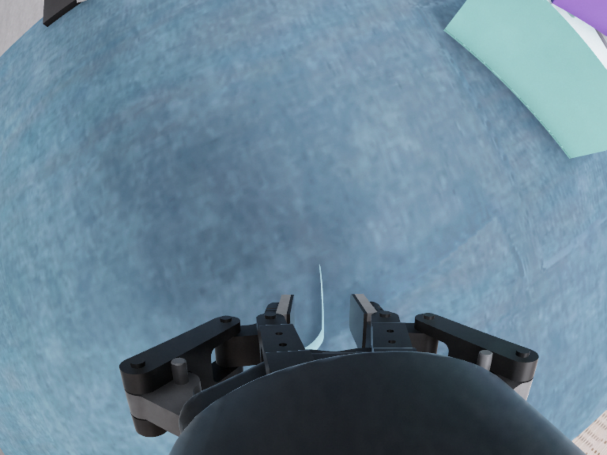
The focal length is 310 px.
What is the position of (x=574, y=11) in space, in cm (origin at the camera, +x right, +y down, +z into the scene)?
(16.8, -13.4, 10.7)

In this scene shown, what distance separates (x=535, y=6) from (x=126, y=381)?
0.896 ft

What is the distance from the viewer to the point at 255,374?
0.082 meters

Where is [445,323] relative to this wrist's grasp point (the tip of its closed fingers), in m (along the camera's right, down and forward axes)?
(0.047, -0.009, -0.053)

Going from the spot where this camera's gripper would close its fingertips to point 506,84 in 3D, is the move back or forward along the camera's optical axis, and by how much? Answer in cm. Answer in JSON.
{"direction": "forward", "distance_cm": 3.7}

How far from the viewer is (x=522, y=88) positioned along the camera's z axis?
7.60 inches

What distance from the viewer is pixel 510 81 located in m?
0.199

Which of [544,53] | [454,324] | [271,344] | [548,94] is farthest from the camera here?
[548,94]

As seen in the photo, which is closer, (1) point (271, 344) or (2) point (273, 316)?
(1) point (271, 344)

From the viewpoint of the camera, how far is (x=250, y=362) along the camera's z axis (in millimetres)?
121

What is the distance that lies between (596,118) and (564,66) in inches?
1.92

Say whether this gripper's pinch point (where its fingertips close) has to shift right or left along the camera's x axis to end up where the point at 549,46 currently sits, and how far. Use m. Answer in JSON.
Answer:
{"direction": "right", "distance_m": 0.155}

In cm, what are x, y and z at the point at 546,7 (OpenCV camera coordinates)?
(14.9, -13.5, 11.6)

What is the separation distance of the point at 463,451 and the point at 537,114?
0.286m

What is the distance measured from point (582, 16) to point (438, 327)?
212 mm

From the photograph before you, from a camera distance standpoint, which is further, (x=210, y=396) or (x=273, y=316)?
(x=273, y=316)

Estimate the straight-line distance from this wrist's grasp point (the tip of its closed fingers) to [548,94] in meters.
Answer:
0.235

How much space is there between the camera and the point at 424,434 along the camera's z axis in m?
0.023

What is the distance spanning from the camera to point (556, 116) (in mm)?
186

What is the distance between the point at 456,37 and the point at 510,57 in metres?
0.049

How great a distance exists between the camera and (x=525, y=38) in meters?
0.151

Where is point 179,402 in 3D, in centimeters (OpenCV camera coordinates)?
(-3.5, 4.9, 7.3)

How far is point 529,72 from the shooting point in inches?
6.86

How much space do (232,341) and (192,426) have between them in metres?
0.082

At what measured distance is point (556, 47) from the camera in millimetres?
136

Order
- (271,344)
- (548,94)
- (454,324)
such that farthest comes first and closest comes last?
(548,94) > (454,324) > (271,344)

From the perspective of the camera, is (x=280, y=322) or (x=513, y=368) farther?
(x=280, y=322)
